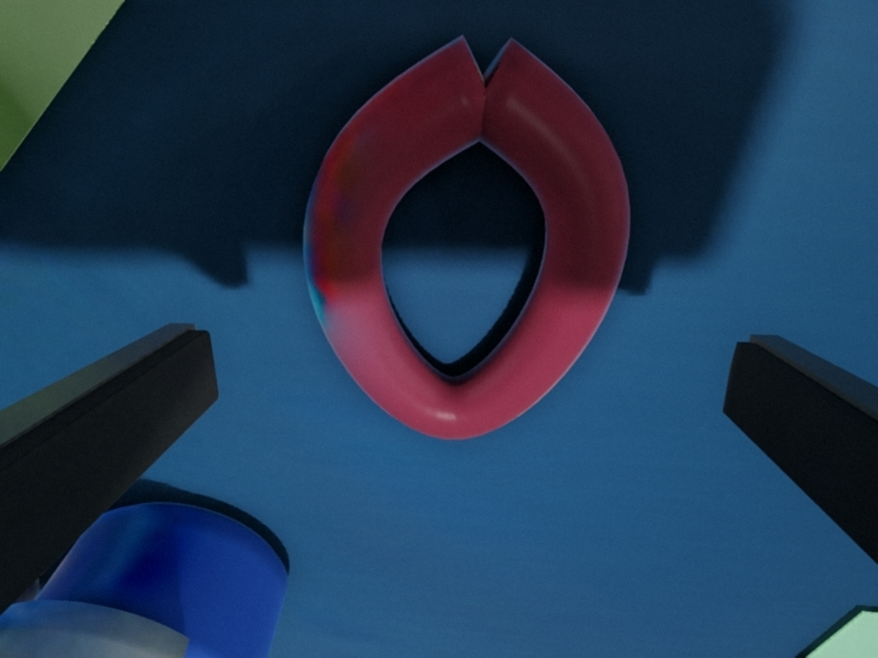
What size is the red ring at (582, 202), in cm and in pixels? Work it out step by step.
Actual size ≈ 6.9 cm
Edge pixels: (341, 363), (592, 112)
Size in pixels = √((592 − 341)² + (363 − 112)²) = 355 px
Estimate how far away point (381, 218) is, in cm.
9.5
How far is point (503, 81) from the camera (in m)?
0.079
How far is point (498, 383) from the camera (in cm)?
11.4
